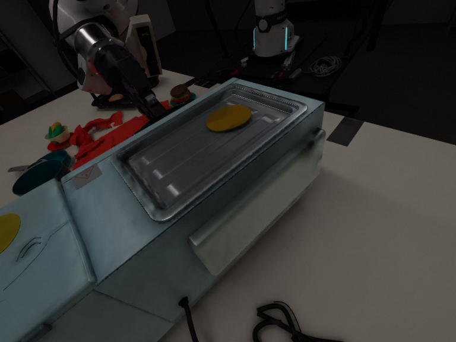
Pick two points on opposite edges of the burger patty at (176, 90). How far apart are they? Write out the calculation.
True size ≈ 6.6 cm
Edges: (170, 94), (186, 86)
Size in the image = √((186 − 170)² + (94 − 86)²) = 18 px
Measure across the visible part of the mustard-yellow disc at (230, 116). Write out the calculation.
True size ≈ 6.7 cm
Edges: (206, 125), (250, 110)
Size in the image = √((250 − 206)² + (125 − 110)²) = 46 px
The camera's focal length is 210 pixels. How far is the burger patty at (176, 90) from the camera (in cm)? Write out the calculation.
Depth = focal length × true size / size in the image = 210 × 6.6 / 18 = 77.0 cm
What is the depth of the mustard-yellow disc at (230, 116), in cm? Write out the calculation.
Depth = focal length × true size / size in the image = 210 × 6.7 / 46 = 30.6 cm
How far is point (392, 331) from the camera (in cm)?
26.2
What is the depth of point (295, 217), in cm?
39.1
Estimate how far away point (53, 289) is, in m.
0.162
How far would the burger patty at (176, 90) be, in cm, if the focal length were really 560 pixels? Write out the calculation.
Depth = focal length × true size / size in the image = 560 × 6.6 / 18 = 205.3 cm
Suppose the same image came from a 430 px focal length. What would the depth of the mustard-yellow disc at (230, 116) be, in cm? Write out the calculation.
Depth = focal length × true size / size in the image = 430 × 6.7 / 46 = 62.6 cm
